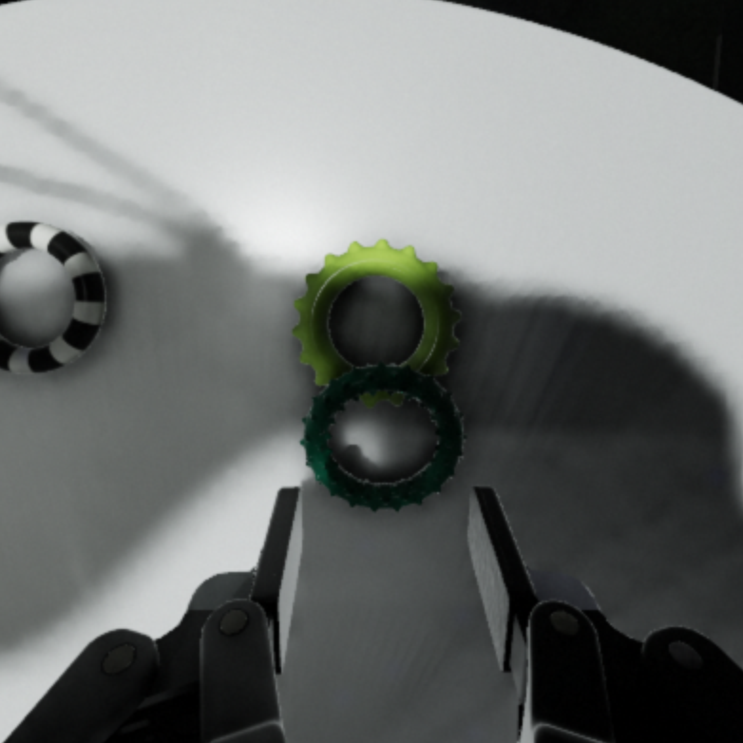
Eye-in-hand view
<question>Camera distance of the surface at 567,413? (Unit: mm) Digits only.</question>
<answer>185</answer>
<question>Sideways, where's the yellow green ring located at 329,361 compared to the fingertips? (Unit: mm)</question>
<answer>19 left</answer>
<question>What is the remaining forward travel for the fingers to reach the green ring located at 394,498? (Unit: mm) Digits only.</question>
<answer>37</answer>
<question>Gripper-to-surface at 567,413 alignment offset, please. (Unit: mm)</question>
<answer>76 right, then 1 up</answer>
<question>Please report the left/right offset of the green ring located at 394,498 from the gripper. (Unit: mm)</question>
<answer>5 right</answer>
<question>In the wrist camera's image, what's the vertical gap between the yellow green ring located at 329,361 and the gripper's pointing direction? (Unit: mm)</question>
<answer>25 up</answer>
